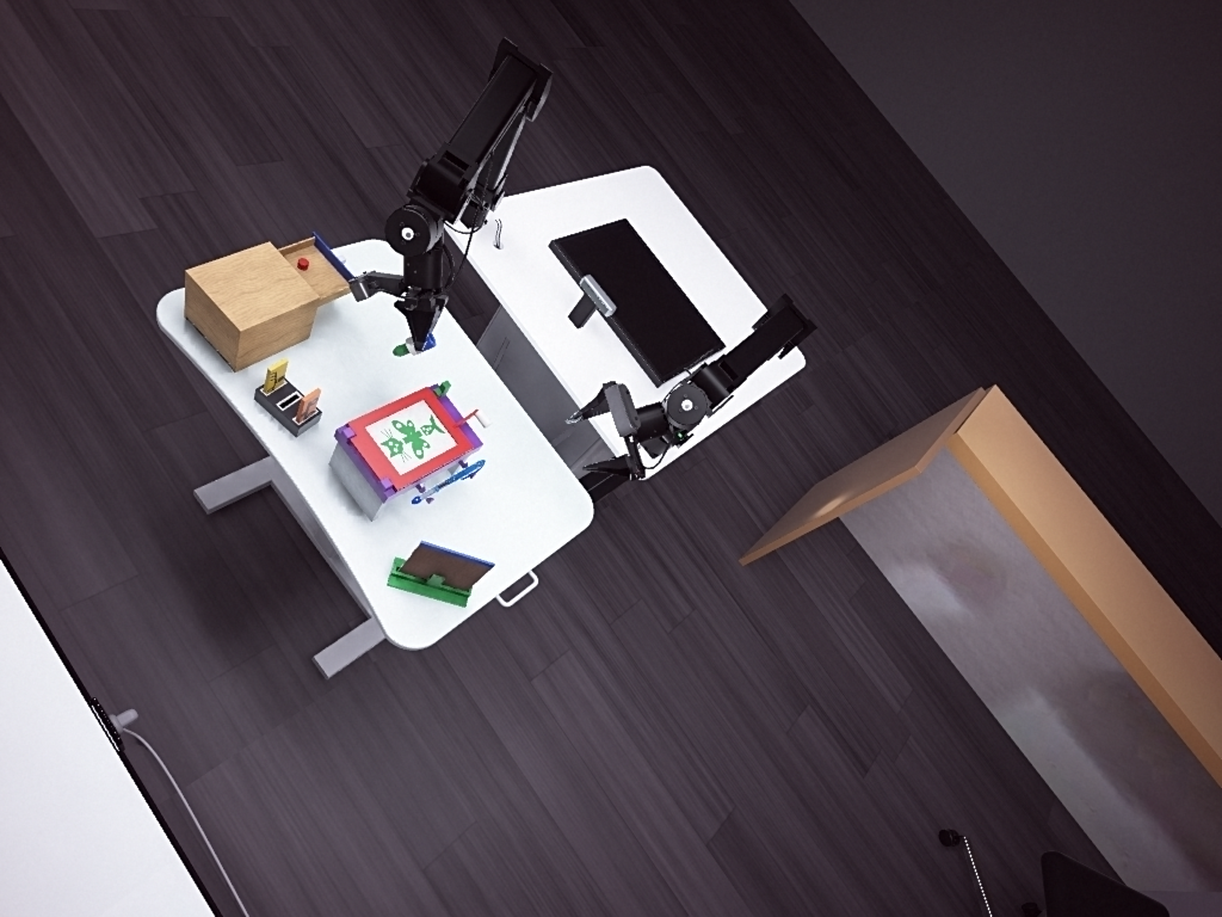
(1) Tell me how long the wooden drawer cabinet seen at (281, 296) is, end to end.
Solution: 26.7 centimeters.
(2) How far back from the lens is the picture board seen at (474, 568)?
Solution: 106.1 centimeters.
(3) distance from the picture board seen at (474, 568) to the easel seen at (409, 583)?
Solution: 12.6 centimeters.
